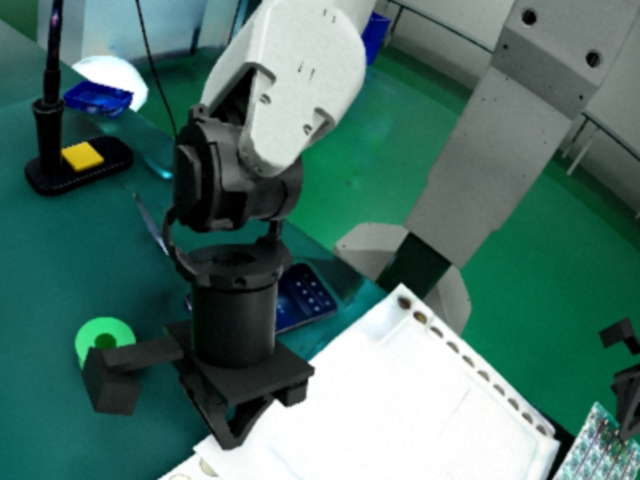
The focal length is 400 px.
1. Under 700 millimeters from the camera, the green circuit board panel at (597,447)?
yes
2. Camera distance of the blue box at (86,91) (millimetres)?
614 millimeters or so.
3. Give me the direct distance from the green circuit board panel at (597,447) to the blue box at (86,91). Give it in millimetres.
My estimate is 941 millimeters.
